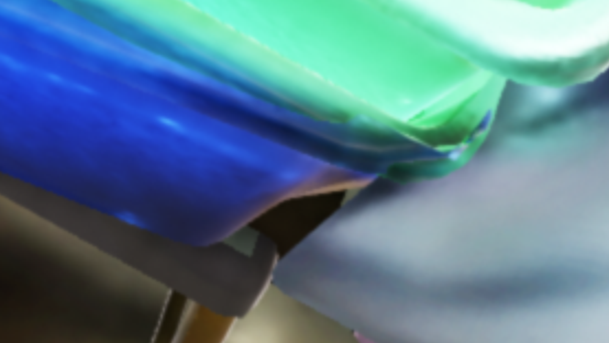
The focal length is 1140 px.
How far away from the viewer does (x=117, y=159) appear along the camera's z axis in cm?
41.4

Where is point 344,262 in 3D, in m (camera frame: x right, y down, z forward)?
(0.011, 0.026, 0.324)

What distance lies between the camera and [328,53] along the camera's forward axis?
36.7 centimetres

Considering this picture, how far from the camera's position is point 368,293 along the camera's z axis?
31.8 cm

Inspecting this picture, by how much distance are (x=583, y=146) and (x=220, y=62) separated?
10.5 centimetres

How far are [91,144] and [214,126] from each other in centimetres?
6.4

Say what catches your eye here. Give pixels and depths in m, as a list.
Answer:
- blue plastic basket (207,168): 0.395 m
- green plastic basket (245,69): 0.321 m

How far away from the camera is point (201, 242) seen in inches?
18.20

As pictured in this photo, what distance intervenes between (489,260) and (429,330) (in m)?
0.025

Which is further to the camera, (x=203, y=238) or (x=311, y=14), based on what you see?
(x=203, y=238)

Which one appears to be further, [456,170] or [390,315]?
[456,170]

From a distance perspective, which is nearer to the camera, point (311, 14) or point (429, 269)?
point (429, 269)

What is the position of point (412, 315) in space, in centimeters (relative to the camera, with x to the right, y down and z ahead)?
(3.0, 4.0, 31.2)

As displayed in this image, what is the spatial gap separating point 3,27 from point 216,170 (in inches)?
3.78

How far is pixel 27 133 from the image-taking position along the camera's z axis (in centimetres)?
42.0

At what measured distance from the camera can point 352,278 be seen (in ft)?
1.054

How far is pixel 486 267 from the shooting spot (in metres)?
0.311

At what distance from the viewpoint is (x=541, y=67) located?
28.3 centimetres
